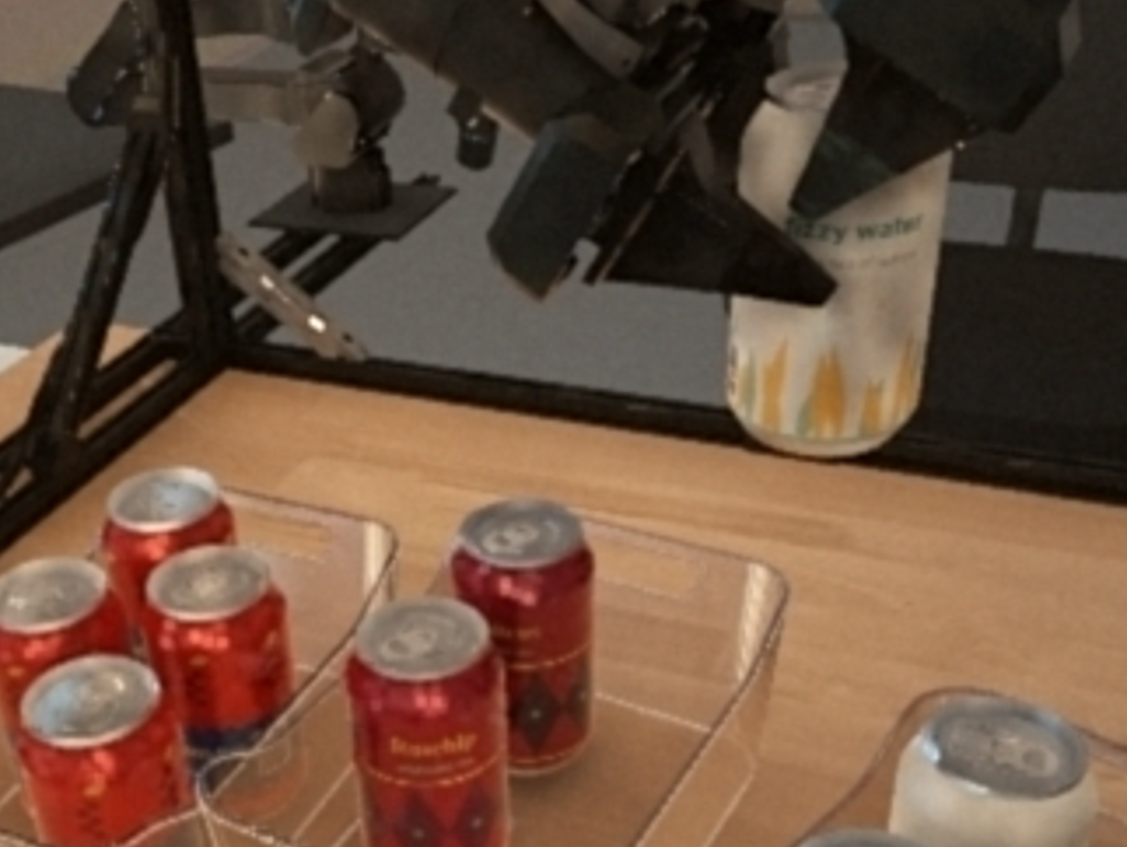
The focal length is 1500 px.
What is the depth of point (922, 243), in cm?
48.4
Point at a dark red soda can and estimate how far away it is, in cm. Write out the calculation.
Position in the image: (418, 659)
Opposite edges: (354, 749), (507, 741)
Size in the image = sqrt((507 - 354)^2 + (749 - 741)^2) = 153 px
True size: about 6.3 cm
Distance = focal length * true size / size in the image = 1500 * 6.3 / 153 = 61.8 cm
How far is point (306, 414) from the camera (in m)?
1.057
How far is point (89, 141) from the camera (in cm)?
154.7
